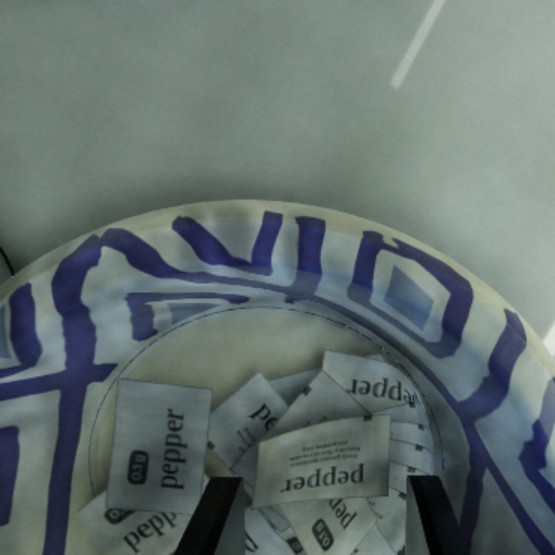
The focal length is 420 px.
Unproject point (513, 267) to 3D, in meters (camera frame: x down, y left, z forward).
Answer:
(-0.003, -0.066, 0.107)

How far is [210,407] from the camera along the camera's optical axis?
12.0 cm

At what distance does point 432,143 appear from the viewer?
104mm

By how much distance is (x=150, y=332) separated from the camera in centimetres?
11.6

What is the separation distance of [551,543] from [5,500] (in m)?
0.124

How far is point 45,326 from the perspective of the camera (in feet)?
0.285

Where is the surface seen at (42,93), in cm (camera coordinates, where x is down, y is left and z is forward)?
(-4.8, 5.8, 11.6)

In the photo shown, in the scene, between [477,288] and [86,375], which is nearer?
[477,288]

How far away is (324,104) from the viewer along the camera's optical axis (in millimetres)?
106

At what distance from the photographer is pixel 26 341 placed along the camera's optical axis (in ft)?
0.289

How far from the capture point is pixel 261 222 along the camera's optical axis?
0.077 m

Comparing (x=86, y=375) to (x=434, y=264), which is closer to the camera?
(x=434, y=264)

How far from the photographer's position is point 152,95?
4.42 inches

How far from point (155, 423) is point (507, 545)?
95 millimetres

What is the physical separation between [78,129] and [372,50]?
7.9 cm

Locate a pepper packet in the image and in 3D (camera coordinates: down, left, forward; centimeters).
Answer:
(294, 456), at (4.5, -0.6, 10.9)

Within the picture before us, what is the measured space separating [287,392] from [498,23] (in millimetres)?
111
